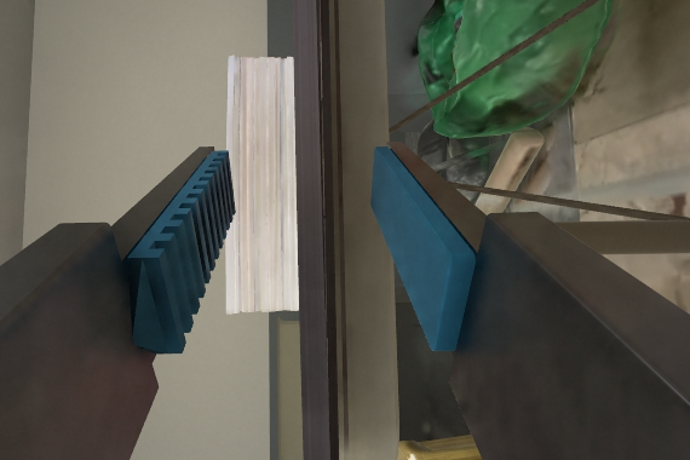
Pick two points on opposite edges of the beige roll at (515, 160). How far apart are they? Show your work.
Physical size ≈ 9.5 cm
Opposite edges: (501, 152), (528, 168)
Size in pixels = √((528 − 501)² + (168 − 152)²) = 31 px
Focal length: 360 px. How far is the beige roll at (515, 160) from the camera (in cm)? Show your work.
Distance = focal length × physical size / size in pixels = 360 × 9.5 / 31 = 110.3 cm
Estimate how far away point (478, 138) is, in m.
1.372
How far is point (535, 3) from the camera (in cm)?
85.7
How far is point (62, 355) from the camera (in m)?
0.031
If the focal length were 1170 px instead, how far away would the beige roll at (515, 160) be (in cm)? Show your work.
Distance = focal length × physical size / size in pixels = 1170 × 9.5 / 31 = 358.5 cm
